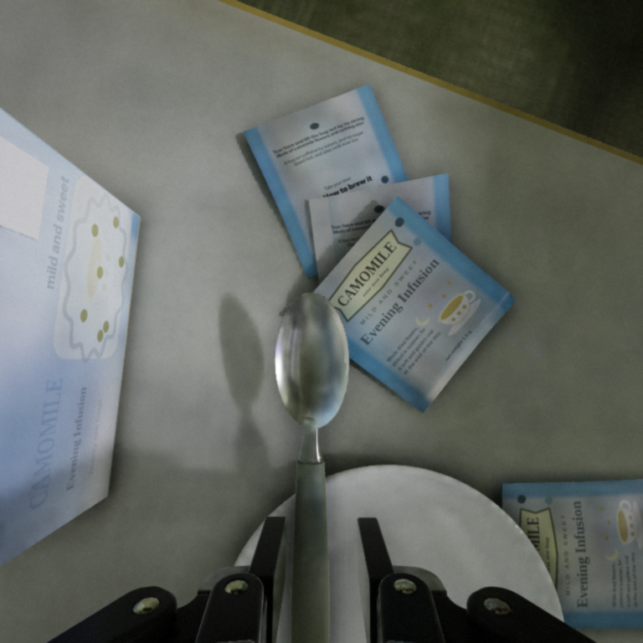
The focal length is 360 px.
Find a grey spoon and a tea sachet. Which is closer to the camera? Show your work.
Grey spoon: pixel (304, 381), depth ≈ 14.7 cm
Tea sachet: pixel (301, 153), depth ≈ 17.1 cm
Compare the depths: 14.7 < 17.1
Answer: grey spoon
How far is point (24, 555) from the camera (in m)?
0.157
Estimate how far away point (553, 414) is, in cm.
16.7
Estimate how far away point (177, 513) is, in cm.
16.0
